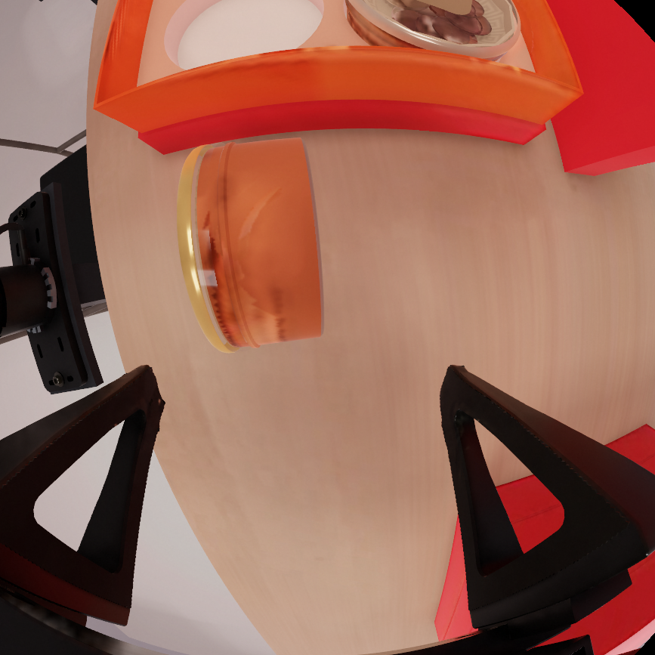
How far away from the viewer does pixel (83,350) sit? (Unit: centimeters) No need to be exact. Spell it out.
Twenty-three centimetres
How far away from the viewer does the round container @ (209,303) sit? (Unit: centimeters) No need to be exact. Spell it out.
Twelve centimetres
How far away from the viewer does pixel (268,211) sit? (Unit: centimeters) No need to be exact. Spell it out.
Eleven centimetres
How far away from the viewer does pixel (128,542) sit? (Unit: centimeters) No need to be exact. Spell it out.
Six centimetres
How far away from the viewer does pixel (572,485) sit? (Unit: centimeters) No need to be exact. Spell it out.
Four centimetres
